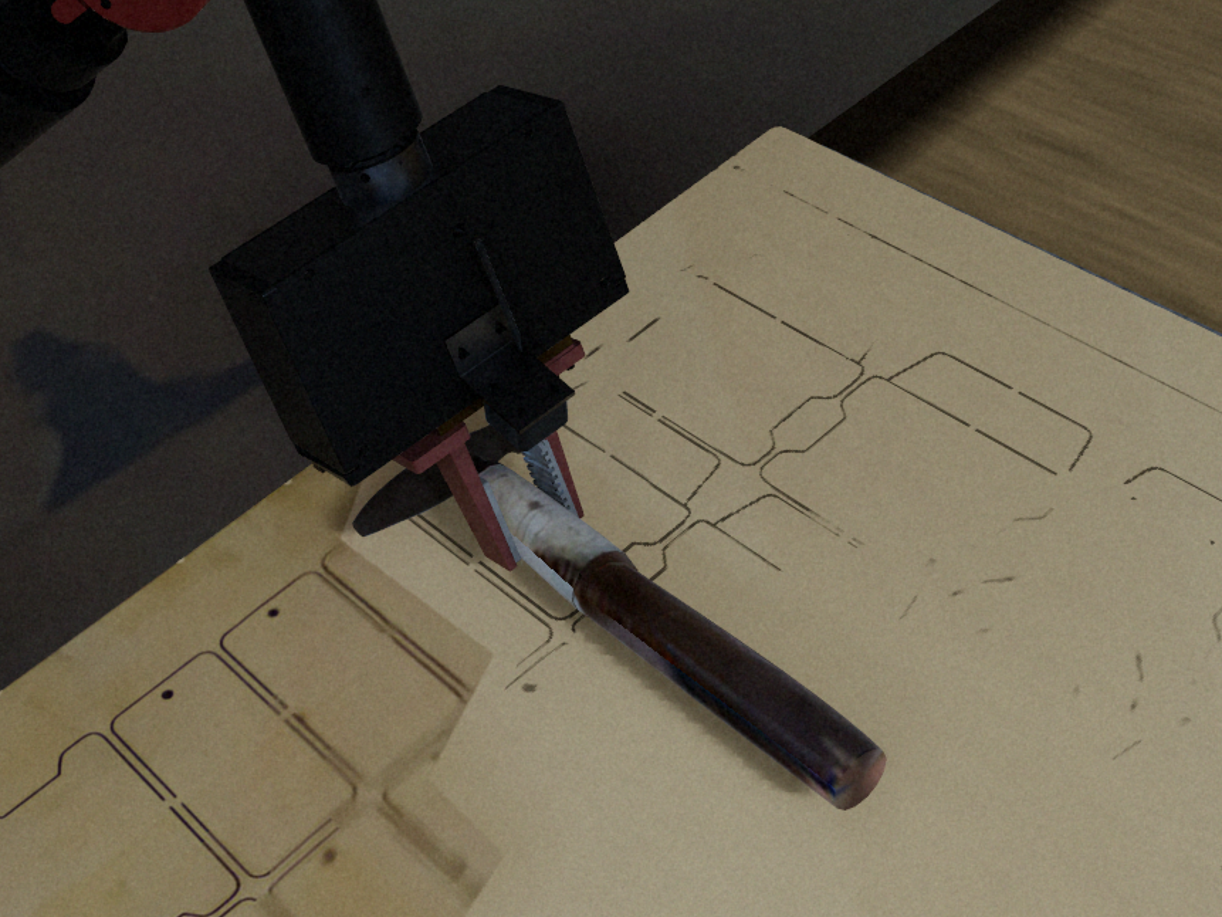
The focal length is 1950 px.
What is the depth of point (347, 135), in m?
0.688
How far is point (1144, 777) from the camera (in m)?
0.713
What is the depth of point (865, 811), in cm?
72.2
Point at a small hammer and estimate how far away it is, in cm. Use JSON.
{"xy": [554, 550], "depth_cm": 76.8}
